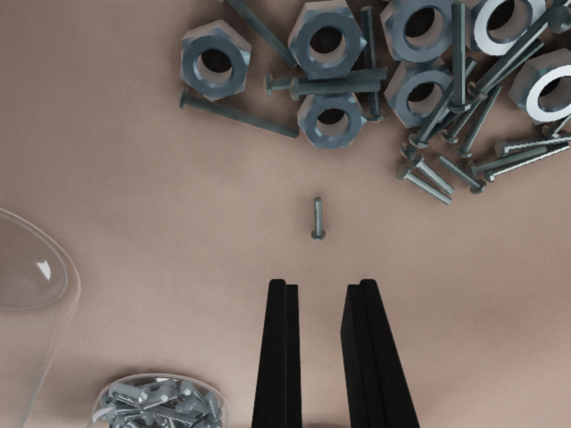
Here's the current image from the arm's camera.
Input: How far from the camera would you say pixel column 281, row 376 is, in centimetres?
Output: 8.2 centimetres.
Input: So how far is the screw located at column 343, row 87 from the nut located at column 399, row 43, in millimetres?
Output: 18 millimetres.
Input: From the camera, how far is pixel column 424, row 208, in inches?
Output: 6.1 inches.
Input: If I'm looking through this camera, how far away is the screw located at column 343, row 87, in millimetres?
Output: 113 millimetres.
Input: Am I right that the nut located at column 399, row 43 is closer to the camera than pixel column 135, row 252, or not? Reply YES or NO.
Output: YES.
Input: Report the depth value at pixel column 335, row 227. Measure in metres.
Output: 0.161 metres.
